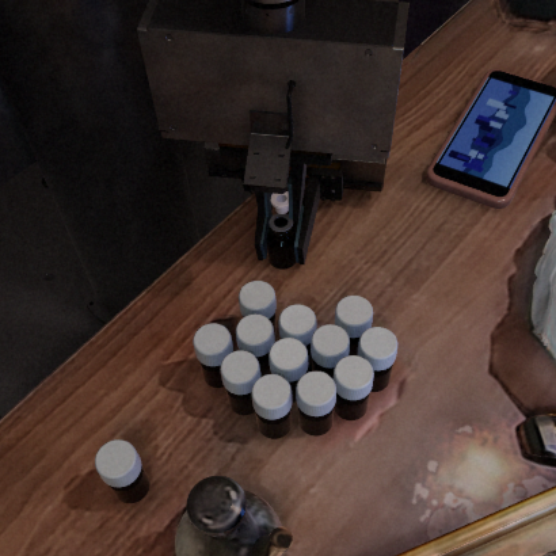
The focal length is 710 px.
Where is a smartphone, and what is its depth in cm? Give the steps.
Location: (498, 121)
Endpoints: (458, 117), (534, 156)
Span in pixels = √((534 - 458)² + (156 - 117)²) = 85 px
Actual span ≈ 8.0 cm
Distance = focal length · actual span / span in pixels = 710 · 8.0 / 85 = 66.8 cm
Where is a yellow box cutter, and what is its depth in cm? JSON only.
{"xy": [551, 427], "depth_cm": 49.0}
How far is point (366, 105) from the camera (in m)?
0.425
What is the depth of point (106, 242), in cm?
81.2
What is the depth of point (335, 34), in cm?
39.7
